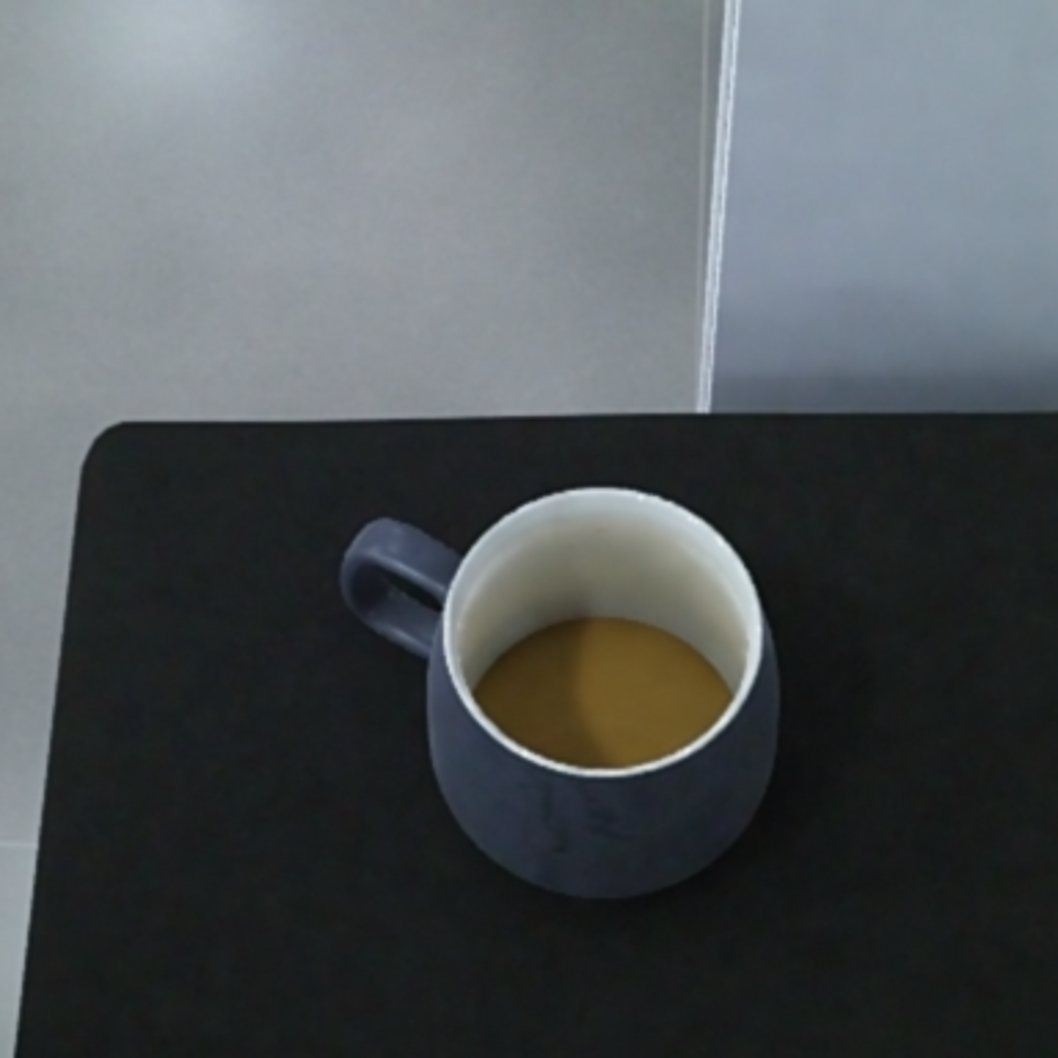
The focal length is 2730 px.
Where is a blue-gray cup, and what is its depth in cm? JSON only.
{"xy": [654, 725], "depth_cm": 74.1}
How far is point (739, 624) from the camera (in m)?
0.710
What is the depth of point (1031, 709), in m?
0.746
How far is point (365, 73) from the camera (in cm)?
178.1
